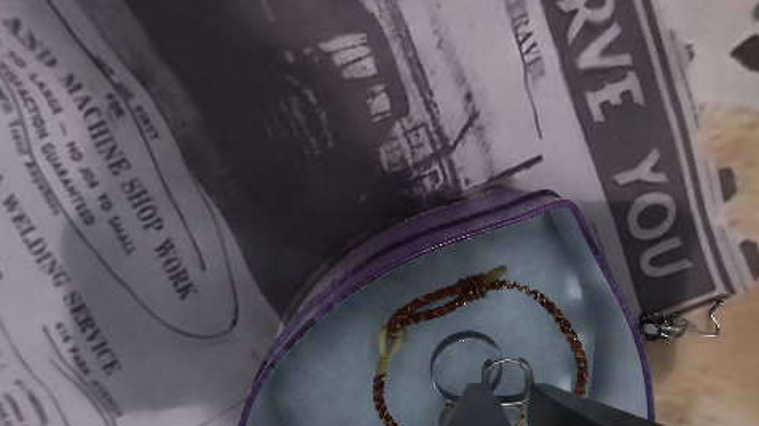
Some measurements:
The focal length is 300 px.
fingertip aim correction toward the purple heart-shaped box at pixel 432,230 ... 1.6 cm to the left; 3.5 cm up
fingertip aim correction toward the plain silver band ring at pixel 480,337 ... 0.2 cm to the left; 0.4 cm up
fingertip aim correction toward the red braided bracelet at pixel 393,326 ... 2.6 cm to the left; 1.1 cm up
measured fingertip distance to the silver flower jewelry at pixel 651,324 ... 7.5 cm
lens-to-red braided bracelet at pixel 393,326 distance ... 7.7 cm
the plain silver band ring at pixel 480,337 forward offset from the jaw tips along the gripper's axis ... 1.9 cm
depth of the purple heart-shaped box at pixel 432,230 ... 7.4 cm
